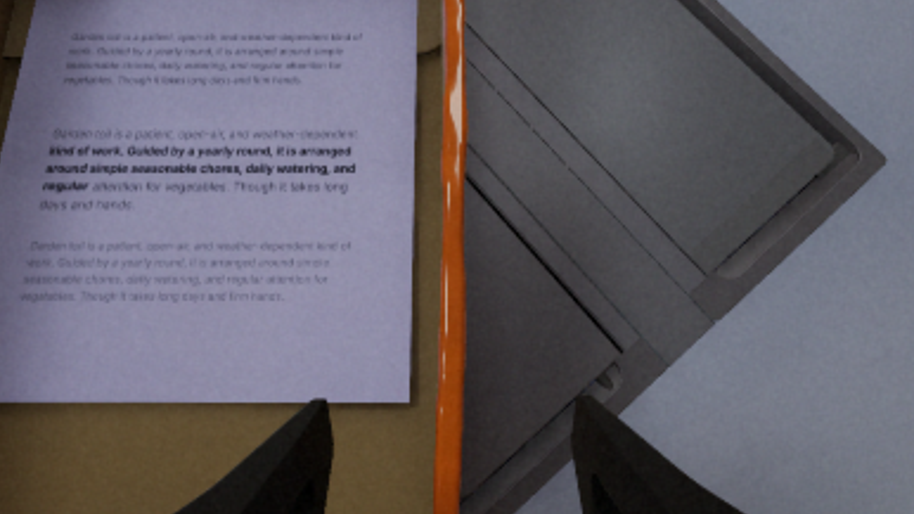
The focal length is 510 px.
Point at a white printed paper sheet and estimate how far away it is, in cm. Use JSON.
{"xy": [237, 55], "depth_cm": 27.1}
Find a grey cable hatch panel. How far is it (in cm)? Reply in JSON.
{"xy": [652, 309], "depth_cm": 26.0}
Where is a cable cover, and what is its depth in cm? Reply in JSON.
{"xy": [550, 1], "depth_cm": 29.8}
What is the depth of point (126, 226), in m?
0.249
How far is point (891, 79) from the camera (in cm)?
29.3
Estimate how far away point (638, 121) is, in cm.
28.1
